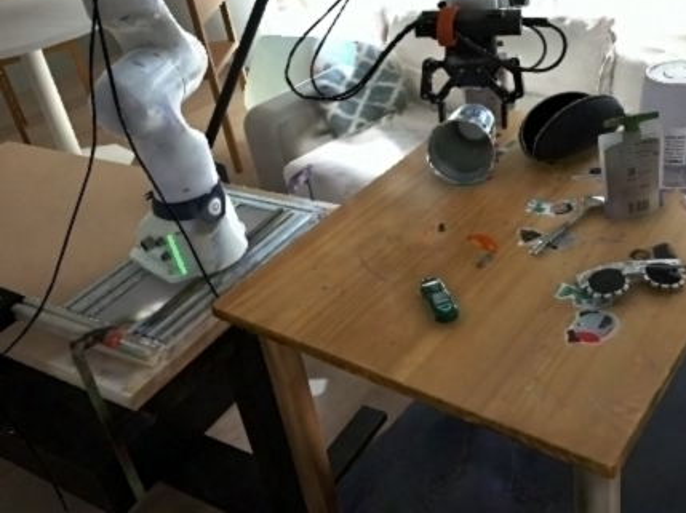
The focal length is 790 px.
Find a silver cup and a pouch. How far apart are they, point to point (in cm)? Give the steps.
Silver cup: at (469, 130), depth: about 119.7 cm
Pouch: at (621, 160), depth: about 94.3 cm
Gap in the image plane: about 17.3 cm
Depth gap = 119.7 - 94.3 = 25.4 cm
Straight-line distance = sqrt(gap in the image plane^2 + depth gap^2) = sqrt(17.3^2 + 25.4^2) = 30.7 cm
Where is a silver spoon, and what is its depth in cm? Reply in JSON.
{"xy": [600, 197], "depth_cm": 99.6}
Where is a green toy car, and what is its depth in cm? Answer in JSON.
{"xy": [437, 298], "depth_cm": 86.0}
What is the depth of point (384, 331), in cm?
84.9
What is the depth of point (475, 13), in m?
1.045
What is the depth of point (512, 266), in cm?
92.0
